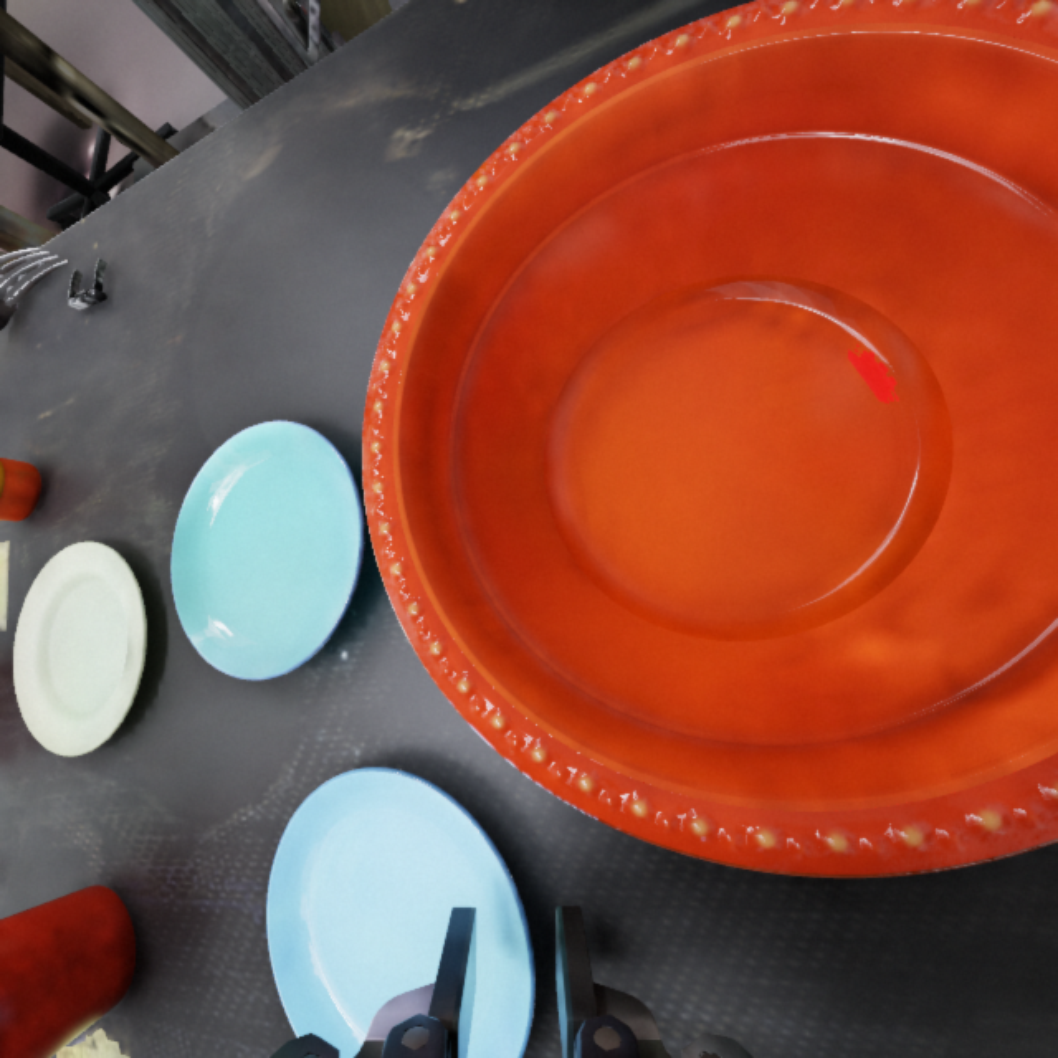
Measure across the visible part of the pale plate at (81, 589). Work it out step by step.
Actual size ≈ 9.7 cm
Opposite edges: (80, 542), (80, 755)
Size in the image = 755 - 542 = 213 px
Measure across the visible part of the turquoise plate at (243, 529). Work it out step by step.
Actual size ≈ 9.9 cm
Opposite edges: (267, 421), (267, 679)
Size in the image = 679 - 421 = 258 px
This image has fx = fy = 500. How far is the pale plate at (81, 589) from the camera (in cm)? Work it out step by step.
Depth = focal length · actual size / size in the image = 500 · 9.7 / 213 = 22.8 cm
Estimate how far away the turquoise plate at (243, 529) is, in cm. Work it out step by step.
Depth = focal length · actual size / size in the image = 500 · 9.9 / 258 = 19.2 cm
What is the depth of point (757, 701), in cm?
11.2
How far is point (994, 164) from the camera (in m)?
0.10
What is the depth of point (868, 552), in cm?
12.9
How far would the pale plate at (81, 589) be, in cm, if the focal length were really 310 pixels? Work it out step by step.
Depth = focal length · actual size / size in the image = 310 · 9.7 / 213 = 14.1 cm
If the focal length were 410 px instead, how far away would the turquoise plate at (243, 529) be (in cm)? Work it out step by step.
Depth = focal length · actual size / size in the image = 410 · 9.9 / 258 = 15.7 cm
